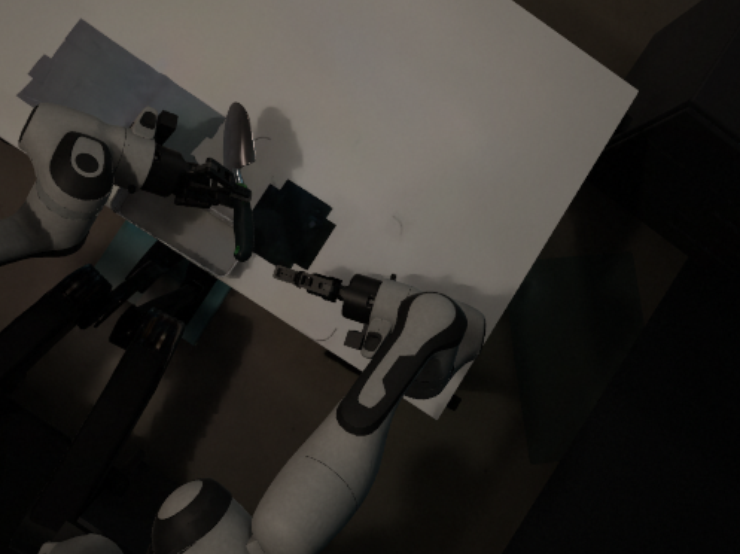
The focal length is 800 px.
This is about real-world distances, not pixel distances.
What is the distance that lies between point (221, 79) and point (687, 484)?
1.816 meters

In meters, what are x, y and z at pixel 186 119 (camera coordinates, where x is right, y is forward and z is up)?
(-0.343, 1.497, 0.294)

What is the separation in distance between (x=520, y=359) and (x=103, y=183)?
1.533 metres

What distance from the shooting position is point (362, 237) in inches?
60.39

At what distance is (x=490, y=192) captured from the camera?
5.178ft

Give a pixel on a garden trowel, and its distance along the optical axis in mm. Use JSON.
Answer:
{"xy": [235, 140], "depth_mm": 1334}

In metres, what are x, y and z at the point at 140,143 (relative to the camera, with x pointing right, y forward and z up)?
(-0.341, 1.187, 0.198)

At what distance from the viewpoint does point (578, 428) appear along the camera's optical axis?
2363mm

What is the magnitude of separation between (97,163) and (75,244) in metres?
0.142

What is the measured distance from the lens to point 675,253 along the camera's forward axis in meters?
2.446

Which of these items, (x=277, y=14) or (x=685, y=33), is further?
(x=685, y=33)

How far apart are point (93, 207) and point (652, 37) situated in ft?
6.287

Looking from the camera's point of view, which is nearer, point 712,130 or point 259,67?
point 259,67

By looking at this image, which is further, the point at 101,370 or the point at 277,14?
the point at 101,370

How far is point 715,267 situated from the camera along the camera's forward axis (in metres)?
2.352

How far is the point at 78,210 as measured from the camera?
1099 millimetres

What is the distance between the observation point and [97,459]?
1614 mm

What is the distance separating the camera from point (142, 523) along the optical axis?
1665mm
